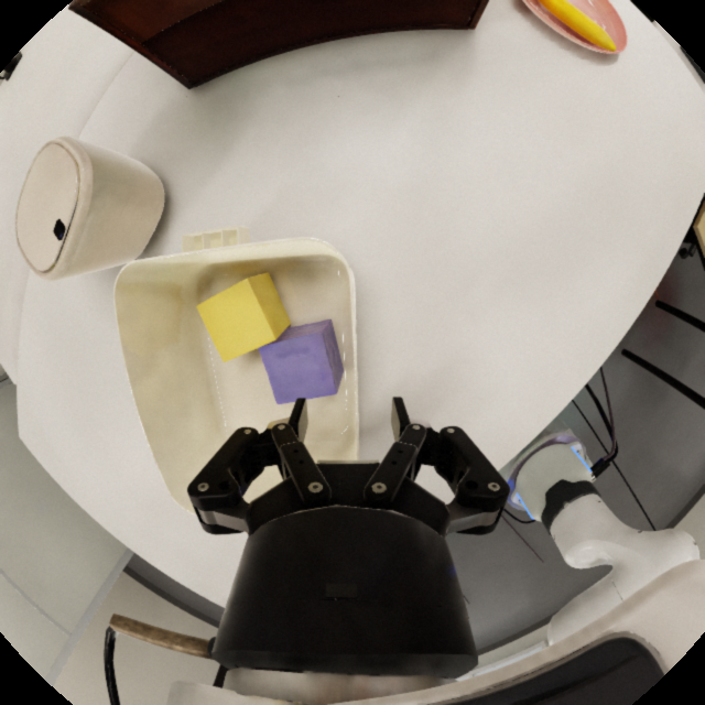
Question: How much approach distance remains between the fingertips and the yellow block @ (x=250, y=326)?
A: 2.5 inches B: 10.4 inches C: 5.1 inches
Answer: A

Question: Along the approach vector, what's the offset from the TCP to the purple cube @ (x=312, y=367)?
A: 4.6 inches B: 2.5 inches C: 8.6 inches
Answer: B

Question: Tell me whether the purple cube @ (x=312, y=367) sits left of the fingers.
A: No B: Yes
Answer: B

Question: Current distance from fingertips to the surface at (x=434, y=102)?
A: 12.4 inches B: 6.7 inches C: 3.6 inches
Answer: A

Question: Should the hand be moved left or right to match up with the yellow block @ (x=250, y=326)?
A: left B: right
Answer: A

Question: The surface at (x=562, y=216) - right of the hand or not?
A: Yes B: No
Answer: A

Question: on the wrist cam picture how far up or down is the yellow block @ (x=250, y=326) from where the fingers aim
A: 1.7 inches up B: 1.7 inches down
Answer: A

